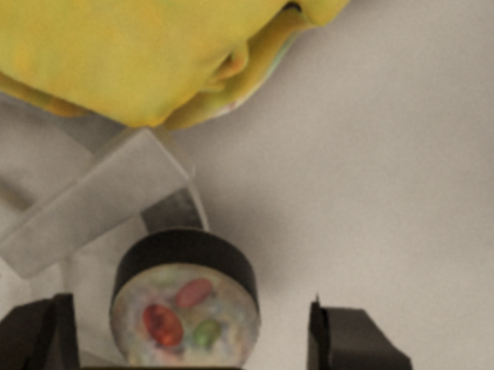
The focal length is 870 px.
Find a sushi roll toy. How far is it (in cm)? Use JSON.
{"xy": [162, 301], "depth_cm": 19.1}
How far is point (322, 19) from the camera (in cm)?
17.5
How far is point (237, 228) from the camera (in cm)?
22.1
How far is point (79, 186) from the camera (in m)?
0.190
